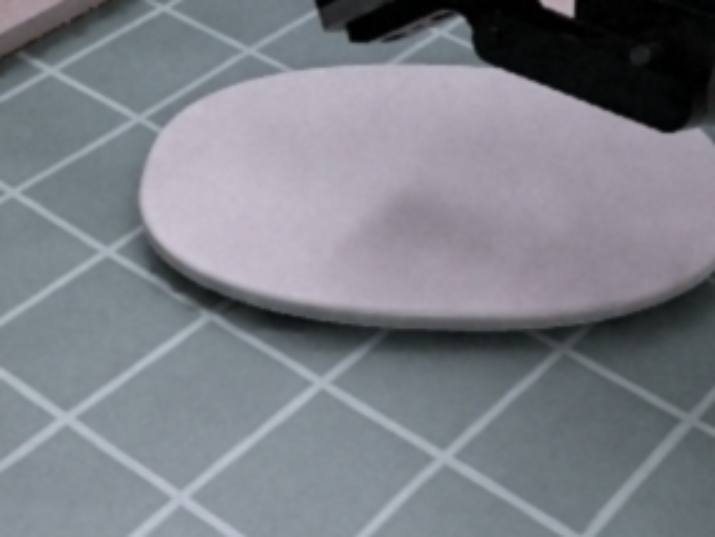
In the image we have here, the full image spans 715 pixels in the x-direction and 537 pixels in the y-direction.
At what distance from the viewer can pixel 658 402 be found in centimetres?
36.3

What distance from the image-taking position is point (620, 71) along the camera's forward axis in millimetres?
329

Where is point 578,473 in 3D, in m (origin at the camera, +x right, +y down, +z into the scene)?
(0.052, 0.048, 0.346)

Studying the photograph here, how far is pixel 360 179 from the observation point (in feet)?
1.359

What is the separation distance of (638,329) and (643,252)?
2.2cm

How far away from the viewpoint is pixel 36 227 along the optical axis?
0.417 meters

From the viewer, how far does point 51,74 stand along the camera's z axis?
47.2 centimetres

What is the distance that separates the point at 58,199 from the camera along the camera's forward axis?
42.6cm

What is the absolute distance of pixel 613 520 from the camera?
1.100ft

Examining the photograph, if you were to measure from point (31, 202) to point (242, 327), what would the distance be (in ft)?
0.263

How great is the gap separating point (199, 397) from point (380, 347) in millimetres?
47

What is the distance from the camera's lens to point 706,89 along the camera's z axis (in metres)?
0.325

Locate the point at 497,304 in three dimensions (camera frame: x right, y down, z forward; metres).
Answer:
(0.035, 0.009, 0.375)

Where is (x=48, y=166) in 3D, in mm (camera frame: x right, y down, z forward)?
(-88, -29, 437)

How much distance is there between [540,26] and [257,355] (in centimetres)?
10.8

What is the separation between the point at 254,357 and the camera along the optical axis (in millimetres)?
377

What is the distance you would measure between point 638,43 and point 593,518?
10.7 cm
